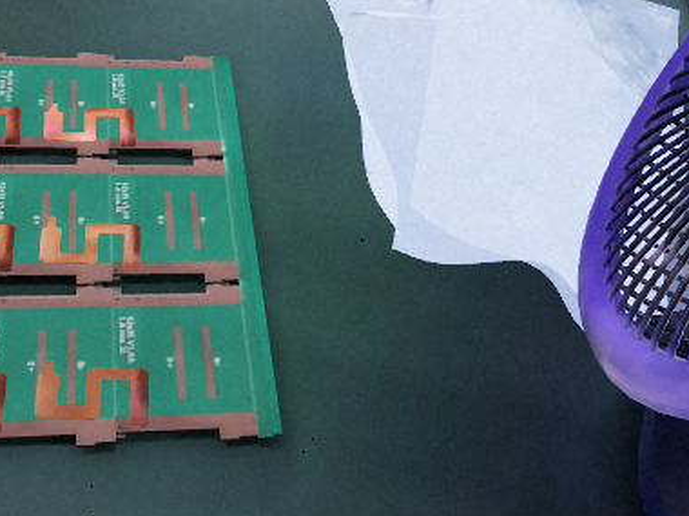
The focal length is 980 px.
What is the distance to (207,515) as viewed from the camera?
0.236 m

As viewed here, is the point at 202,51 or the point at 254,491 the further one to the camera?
the point at 202,51

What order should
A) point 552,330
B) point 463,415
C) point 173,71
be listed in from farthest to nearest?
point 173,71, point 552,330, point 463,415

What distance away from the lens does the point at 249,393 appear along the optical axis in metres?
0.256

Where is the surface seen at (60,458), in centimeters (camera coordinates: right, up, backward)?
(-7.0, -4.9, -23.8)

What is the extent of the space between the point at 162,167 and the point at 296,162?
0.146 feet

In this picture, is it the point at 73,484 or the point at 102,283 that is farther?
the point at 102,283

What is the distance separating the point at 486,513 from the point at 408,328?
0.189 ft

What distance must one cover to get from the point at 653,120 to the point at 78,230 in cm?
15.7

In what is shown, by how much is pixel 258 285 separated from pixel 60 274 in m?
0.055

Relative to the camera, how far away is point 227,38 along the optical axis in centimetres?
35.2

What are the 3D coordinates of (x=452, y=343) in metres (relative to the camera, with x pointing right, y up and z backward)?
(0.031, -0.024, -0.284)

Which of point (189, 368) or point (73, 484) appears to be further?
point (189, 368)

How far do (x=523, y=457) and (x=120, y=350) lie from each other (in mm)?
110

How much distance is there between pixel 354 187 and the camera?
0.316 metres

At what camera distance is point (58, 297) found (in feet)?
0.863

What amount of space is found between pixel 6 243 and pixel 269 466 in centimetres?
9.7

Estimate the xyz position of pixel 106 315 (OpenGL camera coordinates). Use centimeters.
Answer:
(-6.4, -1.6, -26.2)

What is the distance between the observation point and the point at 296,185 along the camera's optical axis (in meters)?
0.312

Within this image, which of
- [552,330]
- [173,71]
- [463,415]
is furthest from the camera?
[173,71]

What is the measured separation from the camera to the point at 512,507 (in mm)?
254

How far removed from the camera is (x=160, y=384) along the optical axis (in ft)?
0.827

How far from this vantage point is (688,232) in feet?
0.587
